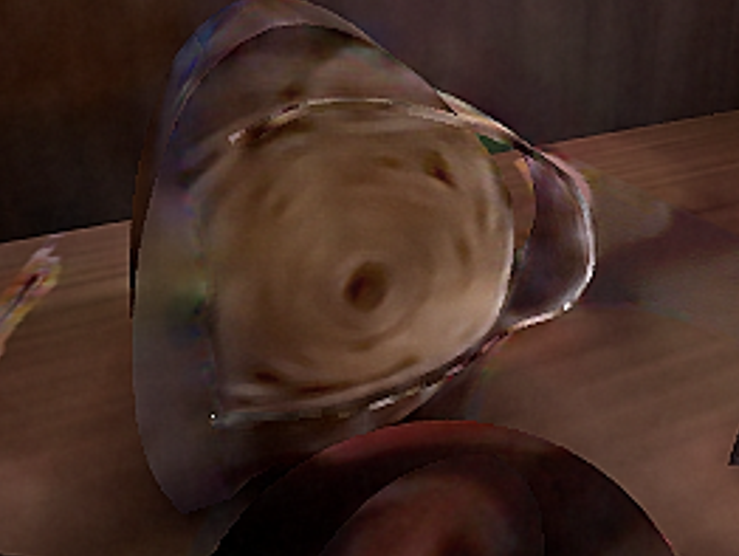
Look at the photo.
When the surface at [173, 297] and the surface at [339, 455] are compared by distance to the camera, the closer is the surface at [339, 455].
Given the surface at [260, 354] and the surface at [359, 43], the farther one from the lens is the surface at [260, 354].
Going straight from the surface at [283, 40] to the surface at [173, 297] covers 0.059m.
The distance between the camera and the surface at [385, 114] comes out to 0.162m.
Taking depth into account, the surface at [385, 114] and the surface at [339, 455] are 0.070m apart.
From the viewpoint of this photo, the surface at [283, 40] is 0.148m away.
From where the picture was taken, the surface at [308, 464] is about 0.133m away.
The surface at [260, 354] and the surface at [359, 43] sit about 0.074m from each other.
